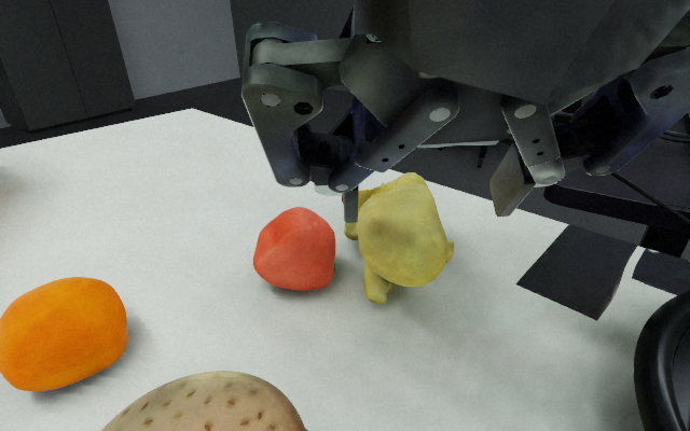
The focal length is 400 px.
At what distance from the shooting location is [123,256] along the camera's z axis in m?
0.296

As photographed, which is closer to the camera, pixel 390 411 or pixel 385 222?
pixel 390 411

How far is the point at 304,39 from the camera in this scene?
122mm

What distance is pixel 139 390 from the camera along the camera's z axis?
0.642ft

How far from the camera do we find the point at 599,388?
0.194 meters

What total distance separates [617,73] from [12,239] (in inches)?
15.92

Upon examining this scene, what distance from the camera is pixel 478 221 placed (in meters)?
0.336

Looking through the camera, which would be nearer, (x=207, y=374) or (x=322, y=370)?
(x=207, y=374)

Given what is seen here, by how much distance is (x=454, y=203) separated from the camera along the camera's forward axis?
36.6 centimetres

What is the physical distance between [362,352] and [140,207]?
0.262 m

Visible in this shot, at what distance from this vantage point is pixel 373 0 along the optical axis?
87 millimetres

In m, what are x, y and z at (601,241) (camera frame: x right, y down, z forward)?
(0.197, 0.020, 0.306)

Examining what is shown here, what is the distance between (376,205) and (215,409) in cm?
14.7

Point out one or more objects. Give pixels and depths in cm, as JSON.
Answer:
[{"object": "red strawberry toy", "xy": [304, 246], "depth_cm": 23.5}, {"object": "yellow toy", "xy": [398, 214], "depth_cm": 21.0}, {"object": "orange fruit toy", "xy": [65, 331], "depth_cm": 18.2}]

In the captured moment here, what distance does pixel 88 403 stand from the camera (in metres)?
0.190

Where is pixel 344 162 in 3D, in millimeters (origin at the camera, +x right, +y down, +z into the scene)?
(0, -20, 152)

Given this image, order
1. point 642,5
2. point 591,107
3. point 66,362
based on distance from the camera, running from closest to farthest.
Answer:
point 642,5 < point 591,107 < point 66,362

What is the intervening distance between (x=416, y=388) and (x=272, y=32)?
0.169 metres
